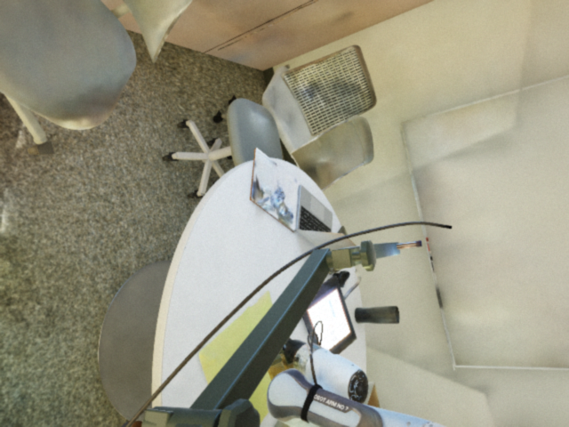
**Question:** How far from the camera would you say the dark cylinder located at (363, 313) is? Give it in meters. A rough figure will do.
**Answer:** 1.8 metres

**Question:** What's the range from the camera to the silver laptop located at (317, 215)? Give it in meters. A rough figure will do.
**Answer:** 1.6 metres

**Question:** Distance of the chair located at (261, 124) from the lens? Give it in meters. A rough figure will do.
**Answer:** 1.8 metres

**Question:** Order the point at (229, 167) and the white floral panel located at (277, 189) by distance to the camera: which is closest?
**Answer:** the white floral panel located at (277, 189)

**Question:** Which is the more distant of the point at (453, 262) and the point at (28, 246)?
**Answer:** the point at (453, 262)

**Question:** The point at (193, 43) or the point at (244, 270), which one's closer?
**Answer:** the point at (244, 270)

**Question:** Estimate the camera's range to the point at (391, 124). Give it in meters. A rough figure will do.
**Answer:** 2.6 metres

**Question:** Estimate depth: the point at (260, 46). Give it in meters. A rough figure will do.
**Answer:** 2.4 metres

